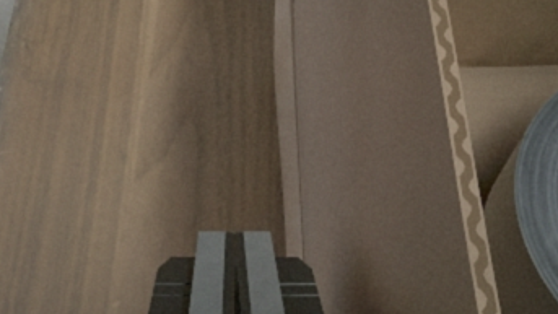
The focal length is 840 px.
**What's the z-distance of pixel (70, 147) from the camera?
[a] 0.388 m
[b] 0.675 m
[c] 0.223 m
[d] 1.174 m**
[a]

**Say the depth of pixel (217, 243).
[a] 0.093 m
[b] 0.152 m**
[b]

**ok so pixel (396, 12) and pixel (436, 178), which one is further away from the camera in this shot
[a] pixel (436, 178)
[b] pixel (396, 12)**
[b]

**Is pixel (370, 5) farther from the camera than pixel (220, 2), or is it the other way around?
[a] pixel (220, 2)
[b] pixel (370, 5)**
[a]

